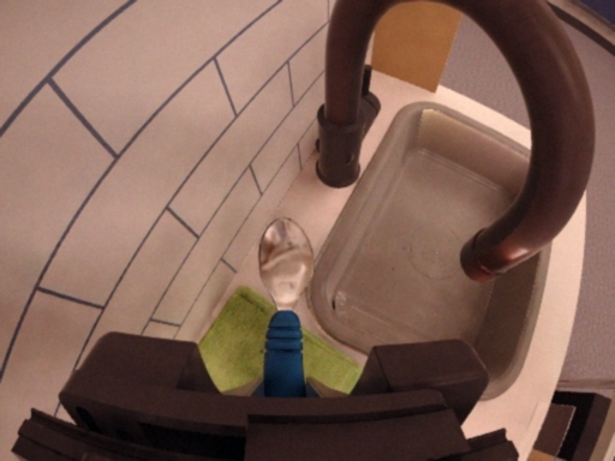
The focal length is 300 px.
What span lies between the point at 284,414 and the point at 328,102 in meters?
0.168

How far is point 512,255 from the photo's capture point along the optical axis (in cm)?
10.1

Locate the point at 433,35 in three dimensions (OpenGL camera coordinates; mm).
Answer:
(114, 178, -221)

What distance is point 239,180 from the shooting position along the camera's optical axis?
6.43 inches

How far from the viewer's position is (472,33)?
1338 mm

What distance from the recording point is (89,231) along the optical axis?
0.268 feet

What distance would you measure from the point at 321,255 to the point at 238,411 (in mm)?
182

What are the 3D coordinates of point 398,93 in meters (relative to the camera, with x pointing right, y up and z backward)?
(0.093, 0.141, -0.280)

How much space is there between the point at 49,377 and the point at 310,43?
0.212m

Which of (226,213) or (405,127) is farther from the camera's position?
(405,127)

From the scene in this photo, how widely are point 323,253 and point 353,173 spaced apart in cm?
6.8

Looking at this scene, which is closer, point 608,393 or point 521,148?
point 521,148

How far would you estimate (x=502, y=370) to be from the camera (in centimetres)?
17.8

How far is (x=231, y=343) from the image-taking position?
190 millimetres

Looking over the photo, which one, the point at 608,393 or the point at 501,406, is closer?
the point at 501,406

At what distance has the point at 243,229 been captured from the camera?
19.7 cm

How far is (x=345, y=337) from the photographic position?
0.631 ft
